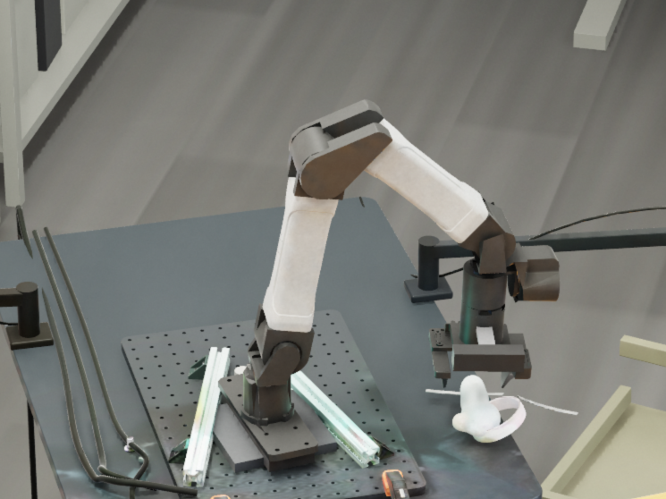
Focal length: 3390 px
Prompt: ok so the hand controller at 475,401 and point 592,309, which one is further away from the camera in this shot
Response: point 592,309

Prompt: How far is the hand controller at 475,401 to point 280,208?
Response: 0.65 m

Prompt: please estimate depth for point 248,454
Response: 4.35 m

Prompt: the depth at point 622,333?
Response: 6.10 m

Prompt: What's the z-distance of point 401,229 from the camera?
Response: 6.43 m

Prompt: How far does the camera sit from point 417,325?
Response: 4.69 m

Prompt: How far off is point 263,456 from whoever took this picture?
Response: 4.35 m

